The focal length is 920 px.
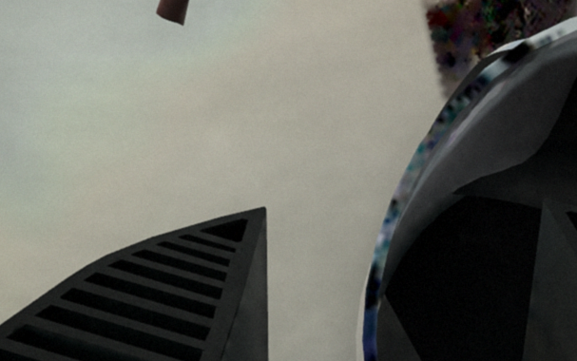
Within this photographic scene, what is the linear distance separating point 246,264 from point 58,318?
0.056 ft

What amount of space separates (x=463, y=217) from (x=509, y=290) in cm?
1.8

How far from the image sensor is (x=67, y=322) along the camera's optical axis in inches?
3.07

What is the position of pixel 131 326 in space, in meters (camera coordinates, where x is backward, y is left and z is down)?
(-0.075, 0.013, 0.012)

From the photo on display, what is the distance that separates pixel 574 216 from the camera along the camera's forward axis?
9.1cm

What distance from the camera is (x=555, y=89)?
0.12 meters

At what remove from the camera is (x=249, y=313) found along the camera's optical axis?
8.5 centimetres

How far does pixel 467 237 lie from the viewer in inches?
7.71

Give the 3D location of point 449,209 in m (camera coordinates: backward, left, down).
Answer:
(-0.198, -0.035, 0.006)

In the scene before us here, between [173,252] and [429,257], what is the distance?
11.7 cm

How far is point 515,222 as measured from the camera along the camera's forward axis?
195 mm

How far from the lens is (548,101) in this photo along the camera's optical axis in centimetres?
11.9

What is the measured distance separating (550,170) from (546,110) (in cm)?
1.9

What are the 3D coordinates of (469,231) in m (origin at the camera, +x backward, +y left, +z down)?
(-0.196, -0.039, 0.011)

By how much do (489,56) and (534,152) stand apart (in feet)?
0.06

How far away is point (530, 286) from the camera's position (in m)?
0.19

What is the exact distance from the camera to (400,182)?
0.10m

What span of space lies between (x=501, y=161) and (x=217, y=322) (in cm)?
7.7
